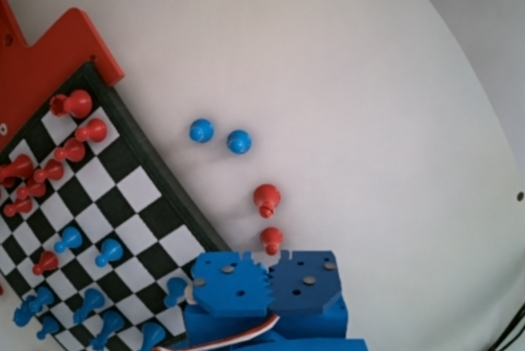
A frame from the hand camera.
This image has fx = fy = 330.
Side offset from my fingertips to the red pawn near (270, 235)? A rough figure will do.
1 cm to the right.
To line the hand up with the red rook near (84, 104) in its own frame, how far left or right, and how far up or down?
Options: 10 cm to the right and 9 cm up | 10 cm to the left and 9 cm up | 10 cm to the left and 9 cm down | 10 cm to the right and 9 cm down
10 cm to the left and 9 cm up
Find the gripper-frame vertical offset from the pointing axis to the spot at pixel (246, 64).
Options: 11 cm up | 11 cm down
11 cm up
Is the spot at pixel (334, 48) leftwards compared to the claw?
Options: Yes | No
No
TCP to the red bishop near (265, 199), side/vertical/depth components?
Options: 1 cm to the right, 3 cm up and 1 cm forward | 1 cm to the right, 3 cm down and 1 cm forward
1 cm to the right, 3 cm up and 1 cm forward
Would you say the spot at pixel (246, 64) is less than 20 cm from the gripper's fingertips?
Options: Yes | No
Yes
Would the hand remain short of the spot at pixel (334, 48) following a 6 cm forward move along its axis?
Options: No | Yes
No
